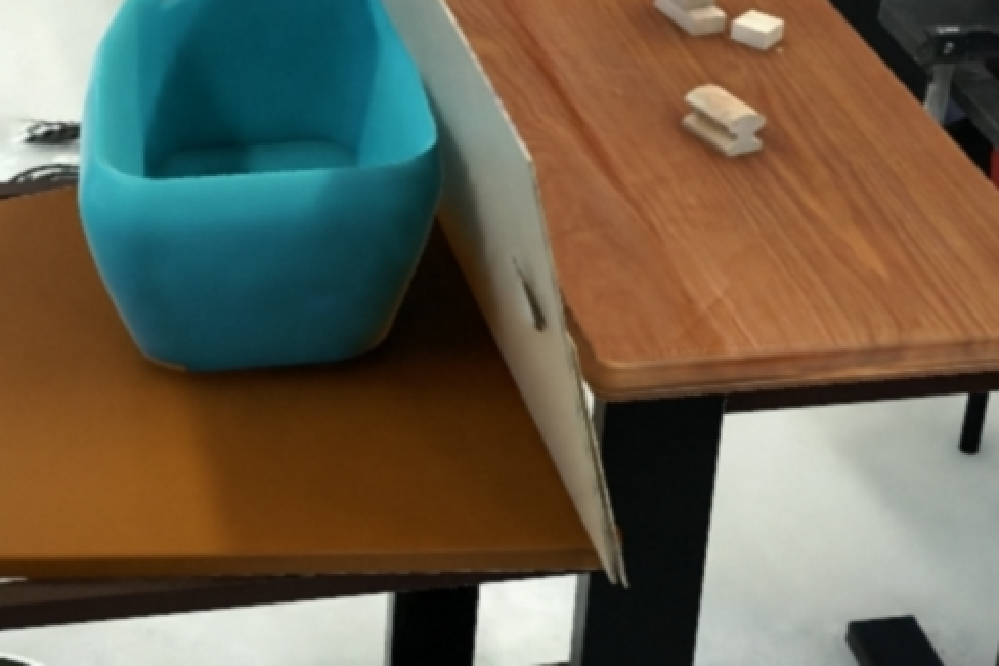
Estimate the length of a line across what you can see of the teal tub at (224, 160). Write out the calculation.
Physical span ≈ 25.6 cm
Edge pixels: (79, 216), (431, 115)
Span in pixels = √((431 − 79)² + (216 − 115)²) = 366 px
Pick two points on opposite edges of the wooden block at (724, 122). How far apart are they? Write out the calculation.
Physical span ≈ 6.4 cm
Edge pixels: (685, 96), (761, 148)
Span in pixels = √((761 − 685)² + (148 − 96)²) = 92 px
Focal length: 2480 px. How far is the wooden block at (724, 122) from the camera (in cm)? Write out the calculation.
Distance from the camera = focal length × physical span ÷ span in pixels = 2480 × 6.4 ÷ 92 = 172.5 cm
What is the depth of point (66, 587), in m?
1.498
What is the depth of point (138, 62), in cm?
190.6
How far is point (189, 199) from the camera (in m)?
1.572
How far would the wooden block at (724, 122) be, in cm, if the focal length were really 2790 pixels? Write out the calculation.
Distance from the camera = focal length × physical span ÷ span in pixels = 2790 × 6.4 ÷ 92 = 194.1 cm
